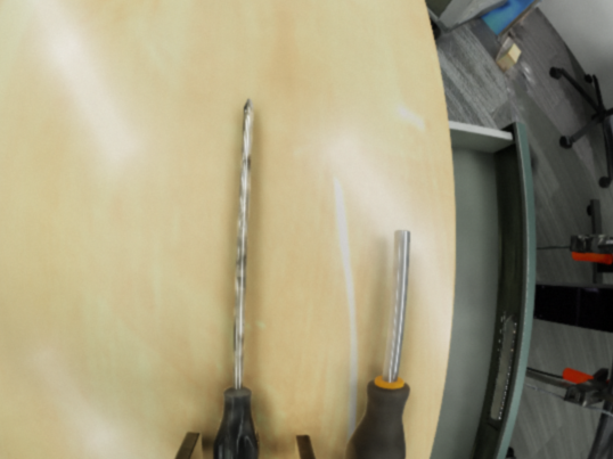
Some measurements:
- Tell me which is closer to the gripper: point x=483, y=293 or point x=385, y=288.
- Point x=385, y=288.
- Operator here: in the gripper camera, should I jog up or down to aim at point x=456, y=145?
- Up.
- Along the approach axis, how far is point x=456, y=145 ahead of the jaws in metres?
- 0.214 metres.
- Gripper needs to go left or right to reach point x=456, y=145?
- Right.
